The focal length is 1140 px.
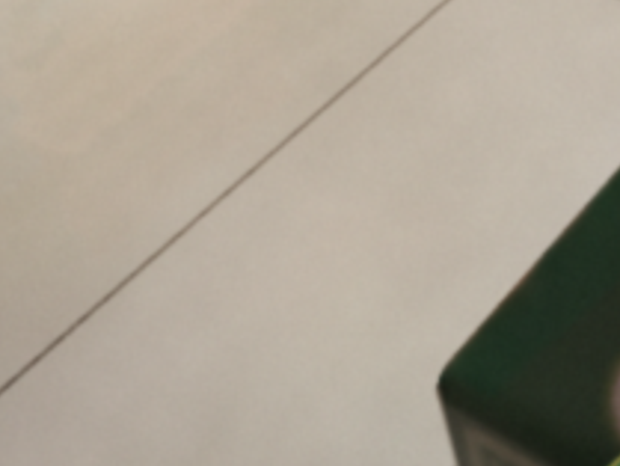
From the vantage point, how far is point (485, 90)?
86.0 centimetres

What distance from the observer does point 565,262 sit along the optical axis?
6.59 inches

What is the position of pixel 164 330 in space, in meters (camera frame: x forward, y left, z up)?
(0.764, 0.092, -0.063)

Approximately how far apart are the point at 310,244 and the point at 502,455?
0.63 meters

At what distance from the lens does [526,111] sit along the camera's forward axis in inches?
32.92

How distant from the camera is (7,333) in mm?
790

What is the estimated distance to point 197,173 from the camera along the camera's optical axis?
0.86 meters

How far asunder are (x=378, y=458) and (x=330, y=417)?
1.67 inches

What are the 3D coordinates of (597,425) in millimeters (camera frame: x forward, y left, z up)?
(147, -38, -25)

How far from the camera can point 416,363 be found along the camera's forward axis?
705 mm

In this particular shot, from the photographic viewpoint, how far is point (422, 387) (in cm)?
69.3

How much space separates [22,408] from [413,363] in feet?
0.80

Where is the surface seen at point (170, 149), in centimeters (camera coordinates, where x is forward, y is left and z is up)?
(88.2, 10.3, 6.3)

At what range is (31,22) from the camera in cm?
103.0

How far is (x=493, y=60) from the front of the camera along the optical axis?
881 mm
